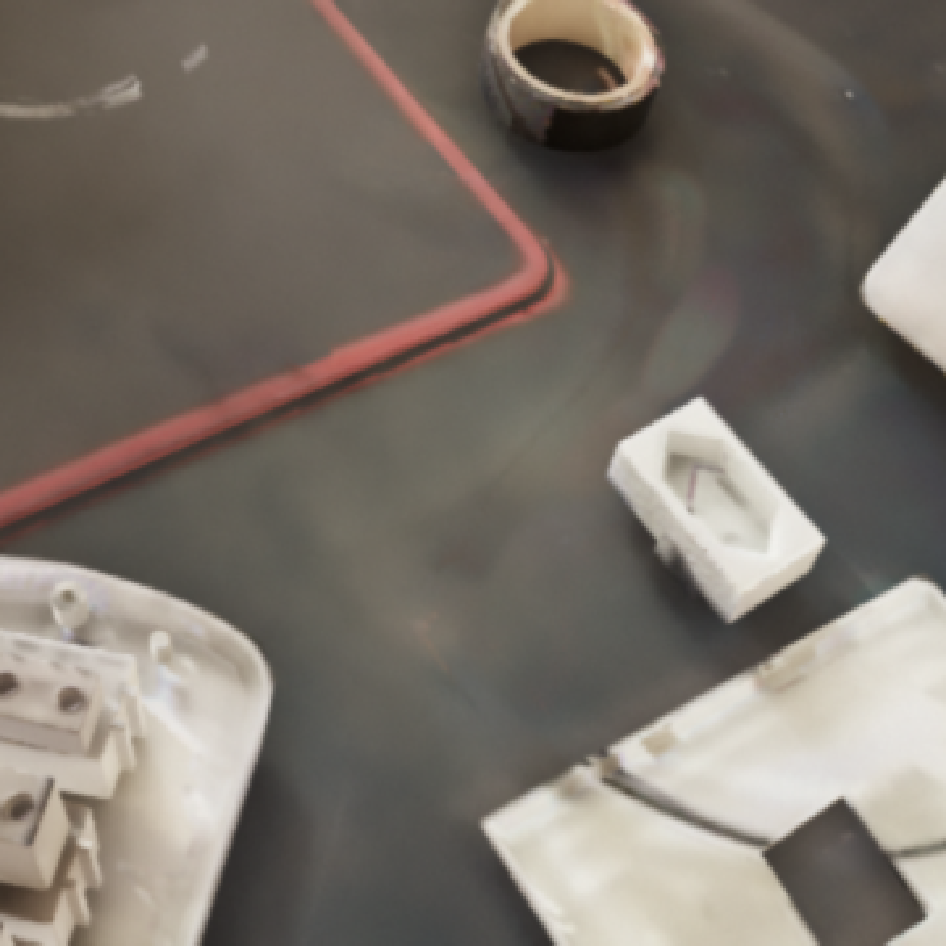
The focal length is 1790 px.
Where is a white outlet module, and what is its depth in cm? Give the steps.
Pixel: (705, 524)
Edges: (639, 431), (776, 590)
Size in the image = √((776 - 639)² + (590 - 431)²) = 210 px
Actual size ≈ 4.5 cm
Depth = focal length × actual size / size in the image = 1790 × 4.5 / 210 = 38.4 cm
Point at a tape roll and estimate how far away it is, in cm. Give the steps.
Pixel: (532, 106)
Edges: (478, 76), (662, 76)
Size in the image = 662 - 478 = 184 px
Actual size ≈ 4.6 cm
Depth = focal length × actual size / size in the image = 1790 × 4.6 / 184 = 44.8 cm
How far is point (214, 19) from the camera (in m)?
0.455
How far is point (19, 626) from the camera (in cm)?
35.2
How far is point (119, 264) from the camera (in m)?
0.409
